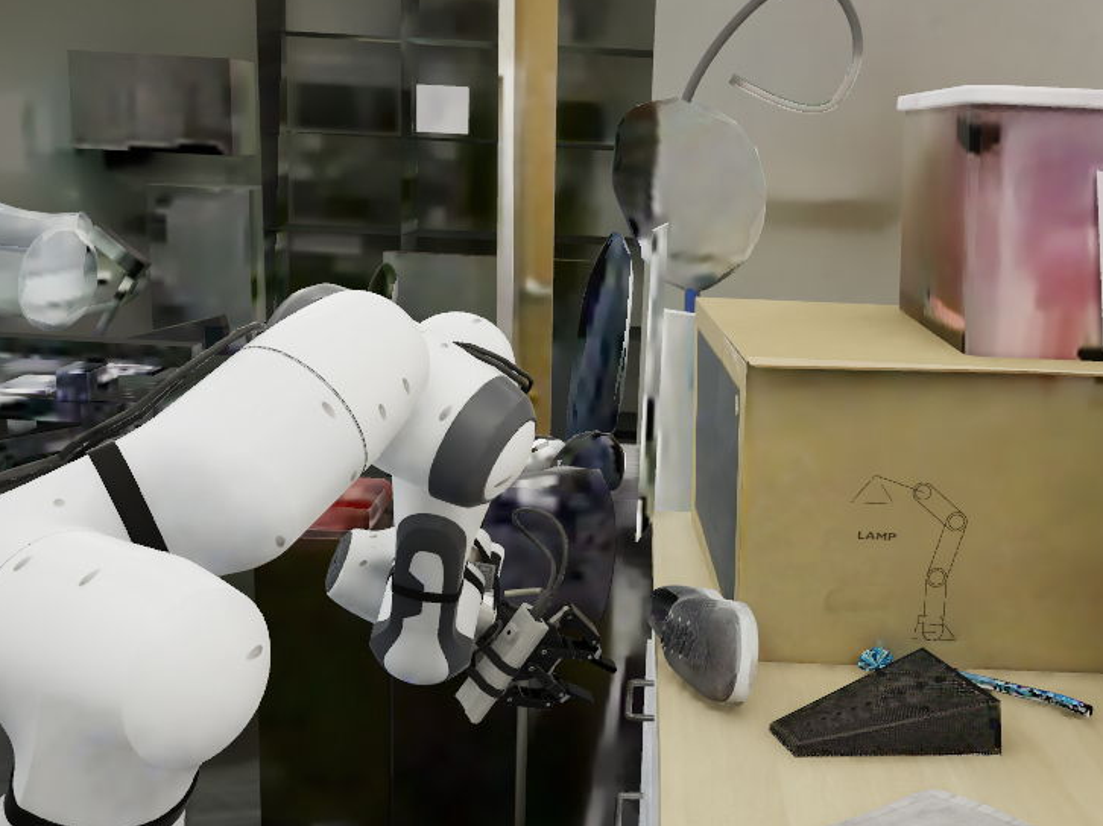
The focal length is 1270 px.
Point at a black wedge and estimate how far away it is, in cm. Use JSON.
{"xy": [891, 706], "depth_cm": 119.6}
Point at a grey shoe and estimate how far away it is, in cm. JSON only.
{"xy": [702, 626], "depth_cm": 124.9}
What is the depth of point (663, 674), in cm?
131.7
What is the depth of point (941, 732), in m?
1.171
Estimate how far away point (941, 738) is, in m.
1.170
